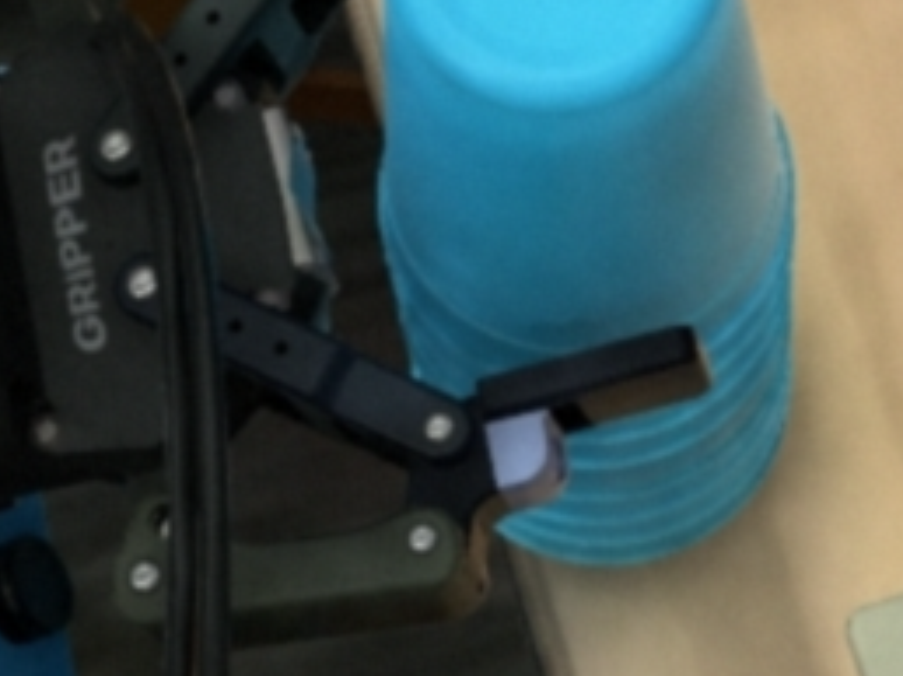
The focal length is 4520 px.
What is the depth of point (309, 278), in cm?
77.2
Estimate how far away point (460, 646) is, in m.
1.96
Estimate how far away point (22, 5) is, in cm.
205.0
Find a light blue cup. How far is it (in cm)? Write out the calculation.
Position in the image: (579, 173)
Opposite edges: (385, 94), (759, 58)
Size in pixels = √((759 − 385)² + (94 − 58)²) = 376 px
Physical size ≈ 6.1 cm
Distance = focal length × physical size ÷ size in pixels = 4520 × 6.1 ÷ 376 = 73.3 cm
